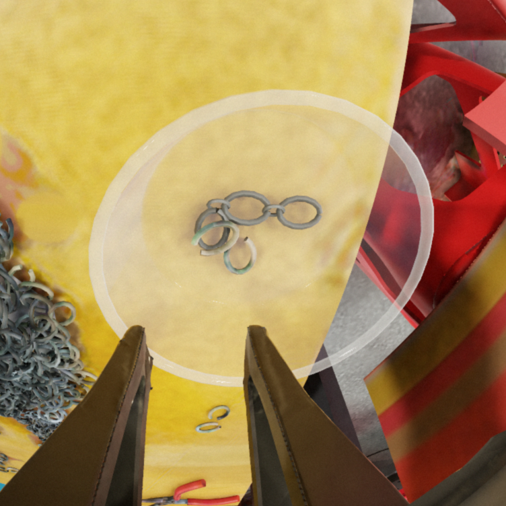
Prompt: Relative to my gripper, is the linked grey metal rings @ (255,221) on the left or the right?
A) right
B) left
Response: A

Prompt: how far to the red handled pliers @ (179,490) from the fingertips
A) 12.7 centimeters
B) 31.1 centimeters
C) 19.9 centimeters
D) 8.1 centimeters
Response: B

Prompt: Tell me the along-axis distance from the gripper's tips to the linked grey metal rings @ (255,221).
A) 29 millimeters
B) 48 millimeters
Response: B

